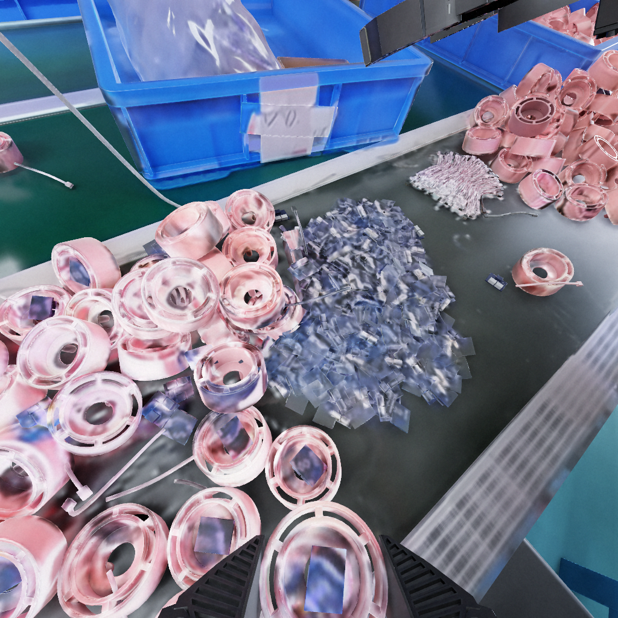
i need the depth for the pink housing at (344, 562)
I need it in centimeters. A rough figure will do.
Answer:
The depth is 14 centimeters.
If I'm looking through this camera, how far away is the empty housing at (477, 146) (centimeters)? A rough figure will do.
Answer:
50 centimeters, roughly.
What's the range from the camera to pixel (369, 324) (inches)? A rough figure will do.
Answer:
Its depth is about 12 inches.
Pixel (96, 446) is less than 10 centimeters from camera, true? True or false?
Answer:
False
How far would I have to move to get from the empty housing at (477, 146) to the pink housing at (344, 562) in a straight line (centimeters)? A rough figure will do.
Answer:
Straight line: 59 centimeters.
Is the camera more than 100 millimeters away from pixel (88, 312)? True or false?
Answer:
True
